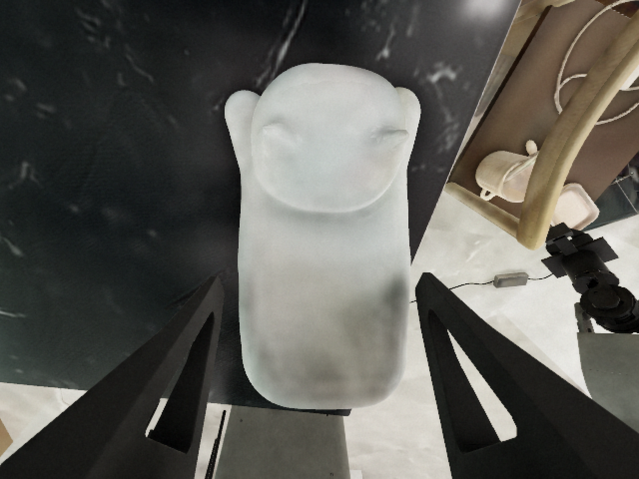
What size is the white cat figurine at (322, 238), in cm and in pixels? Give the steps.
Real span ~ 13.8 cm
Edges: (322, 63), (322, 408)
Span in pixels = 408 - 63 = 345 px
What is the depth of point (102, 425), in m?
0.060
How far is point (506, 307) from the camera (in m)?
1.330
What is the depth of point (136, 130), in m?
0.142
